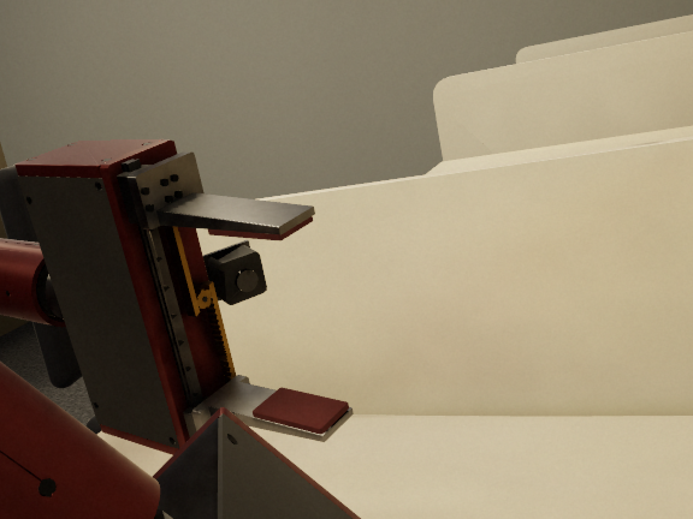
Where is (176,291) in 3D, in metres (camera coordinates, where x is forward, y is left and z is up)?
(0.393, 0.084, -0.016)

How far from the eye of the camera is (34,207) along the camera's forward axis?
1.308ft

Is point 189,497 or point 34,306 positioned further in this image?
point 34,306

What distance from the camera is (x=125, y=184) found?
35.5 centimetres

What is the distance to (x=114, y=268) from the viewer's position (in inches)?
14.99

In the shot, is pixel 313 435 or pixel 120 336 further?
pixel 120 336

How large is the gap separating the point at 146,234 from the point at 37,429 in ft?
0.702

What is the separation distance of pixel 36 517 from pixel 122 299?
0.240 metres

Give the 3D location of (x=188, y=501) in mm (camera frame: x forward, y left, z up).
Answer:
(223, 44, -68)

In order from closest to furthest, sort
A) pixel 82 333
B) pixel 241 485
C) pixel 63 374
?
pixel 241 485 < pixel 82 333 < pixel 63 374

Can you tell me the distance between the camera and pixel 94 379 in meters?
0.433

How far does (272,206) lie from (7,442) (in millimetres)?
202

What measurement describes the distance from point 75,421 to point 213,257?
0.250 metres

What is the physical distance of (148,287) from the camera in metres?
0.378

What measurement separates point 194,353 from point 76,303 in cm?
6.8

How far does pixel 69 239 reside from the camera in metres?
0.393

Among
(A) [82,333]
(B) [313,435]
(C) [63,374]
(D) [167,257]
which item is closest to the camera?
(B) [313,435]

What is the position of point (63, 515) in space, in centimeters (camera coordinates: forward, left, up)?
(15.7, 5.6, -5.1)

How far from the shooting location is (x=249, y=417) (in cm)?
38.3

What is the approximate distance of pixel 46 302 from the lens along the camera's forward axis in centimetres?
44.3

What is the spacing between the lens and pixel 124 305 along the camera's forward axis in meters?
0.389

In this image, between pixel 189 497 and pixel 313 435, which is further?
pixel 313 435

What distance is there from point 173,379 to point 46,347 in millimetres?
1184
